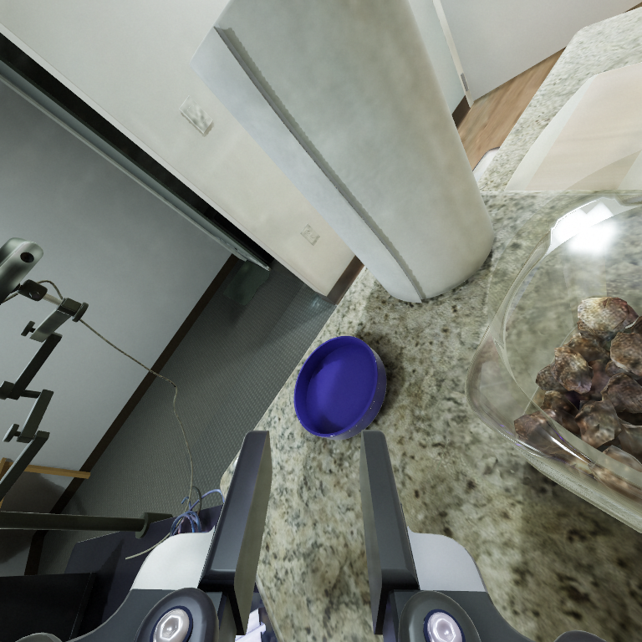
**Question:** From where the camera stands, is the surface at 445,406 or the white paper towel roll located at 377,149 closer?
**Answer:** The white paper towel roll located at 377,149.

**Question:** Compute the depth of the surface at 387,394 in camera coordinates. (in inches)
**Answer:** 12.2 inches.

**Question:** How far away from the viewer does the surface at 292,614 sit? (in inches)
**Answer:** 10.5 inches.

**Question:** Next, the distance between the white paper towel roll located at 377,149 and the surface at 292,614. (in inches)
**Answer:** 15.4 inches.

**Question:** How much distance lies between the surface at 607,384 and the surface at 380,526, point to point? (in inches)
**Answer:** 7.6 inches.

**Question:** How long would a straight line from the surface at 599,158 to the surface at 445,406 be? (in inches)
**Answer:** 15.1 inches.

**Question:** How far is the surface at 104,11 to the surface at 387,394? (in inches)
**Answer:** 59.9 inches.

